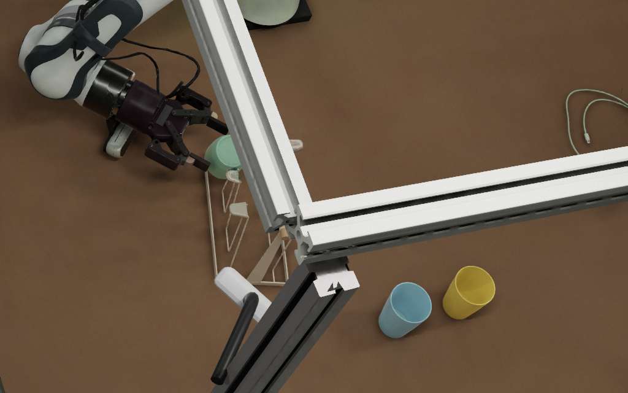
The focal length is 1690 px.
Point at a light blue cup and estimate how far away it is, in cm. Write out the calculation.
Position in the image: (397, 322)
Edge pixels: (393, 337), (419, 285)
Apparent size = sqrt((419 - 393)**2 + (337 - 285)**2) = 58 px
Real size ~ 10.2 cm
Distance = focal length * real size / apparent size = 1690 * 10.2 / 58 = 297.2 cm
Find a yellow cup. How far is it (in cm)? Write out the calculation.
Position in the image: (458, 300)
Edge pixels: (447, 313), (487, 273)
Apparent size = sqrt((487 - 447)**2 + (313 - 273)**2) = 57 px
Real size ~ 9.9 cm
Distance = focal length * real size / apparent size = 1690 * 9.9 / 57 = 293.5 cm
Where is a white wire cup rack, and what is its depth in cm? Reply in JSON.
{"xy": [263, 268], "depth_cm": 275.1}
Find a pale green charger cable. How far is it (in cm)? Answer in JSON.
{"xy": [588, 141], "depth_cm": 316.4}
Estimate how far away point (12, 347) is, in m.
2.61
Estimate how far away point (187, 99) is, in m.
2.81
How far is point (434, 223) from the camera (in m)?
1.46
